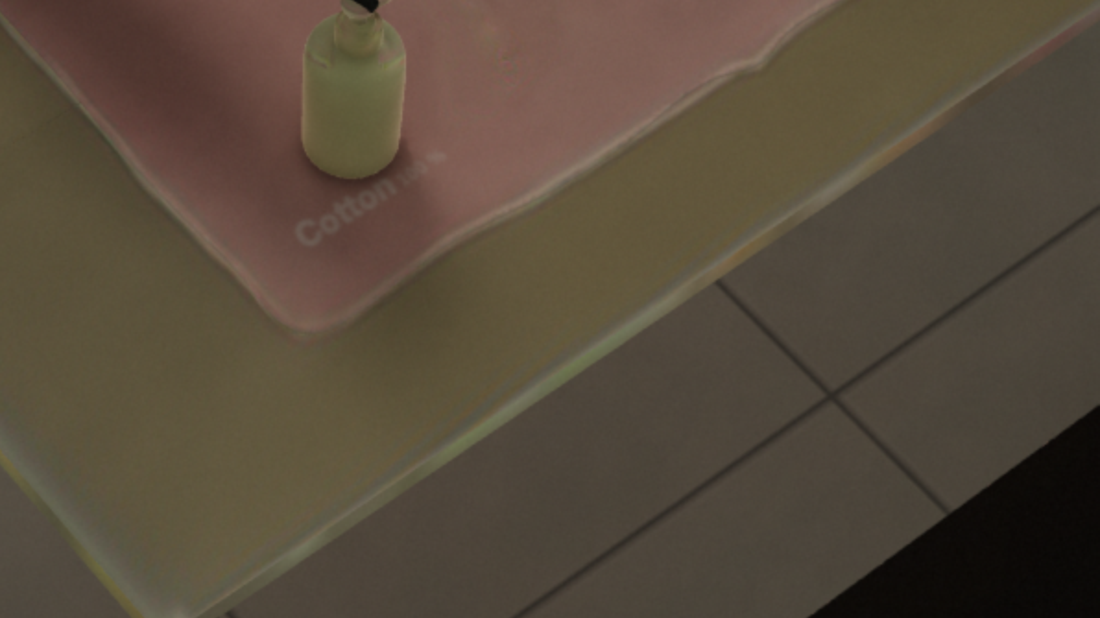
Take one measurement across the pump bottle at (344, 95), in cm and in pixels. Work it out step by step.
Real span ≈ 7.4 cm
Edges: (302, 95), (404, 95)
Span in pixels = 404 − 302 = 102 px
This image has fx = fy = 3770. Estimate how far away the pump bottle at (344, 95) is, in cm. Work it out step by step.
Depth = focal length × real span / span in pixels = 3770 × 7.4 / 102 = 273.5 cm
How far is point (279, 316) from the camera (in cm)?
272.4
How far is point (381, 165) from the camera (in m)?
2.787
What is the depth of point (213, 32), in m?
2.860
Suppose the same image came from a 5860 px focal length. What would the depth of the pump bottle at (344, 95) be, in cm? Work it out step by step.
Depth = focal length × real span / span in pixels = 5860 × 7.4 / 102 = 425.1 cm
